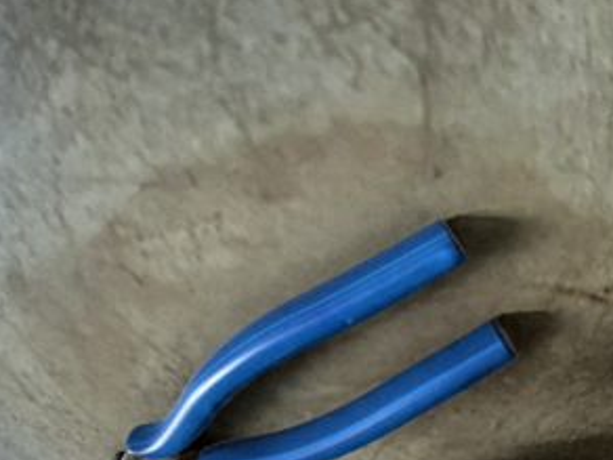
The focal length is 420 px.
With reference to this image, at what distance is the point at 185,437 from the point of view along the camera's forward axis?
0.13 metres

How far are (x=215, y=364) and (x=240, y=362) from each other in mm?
11

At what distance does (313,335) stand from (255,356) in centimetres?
1.9

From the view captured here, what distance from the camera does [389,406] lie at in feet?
0.41

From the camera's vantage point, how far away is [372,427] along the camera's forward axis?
125 mm

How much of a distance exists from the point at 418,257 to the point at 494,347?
0.04m

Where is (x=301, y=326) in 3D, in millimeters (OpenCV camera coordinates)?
(-1, 26, 111)

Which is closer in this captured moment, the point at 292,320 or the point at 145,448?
the point at 292,320

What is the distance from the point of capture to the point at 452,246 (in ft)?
0.33

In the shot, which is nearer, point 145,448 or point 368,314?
point 368,314

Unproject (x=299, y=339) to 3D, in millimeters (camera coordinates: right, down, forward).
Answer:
(-2, 29, 111)

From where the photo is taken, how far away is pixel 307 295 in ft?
0.39

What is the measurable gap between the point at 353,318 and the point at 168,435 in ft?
0.27

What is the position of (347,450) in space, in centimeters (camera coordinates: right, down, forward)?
(1.3, 7.4, 12.9)

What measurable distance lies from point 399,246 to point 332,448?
0.242 ft

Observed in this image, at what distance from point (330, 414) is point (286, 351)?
0.04m

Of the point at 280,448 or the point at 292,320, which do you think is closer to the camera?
the point at 292,320

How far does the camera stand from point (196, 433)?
0.13 m

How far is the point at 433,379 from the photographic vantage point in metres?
0.12

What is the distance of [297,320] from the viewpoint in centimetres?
11.2

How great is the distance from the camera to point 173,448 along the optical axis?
135mm
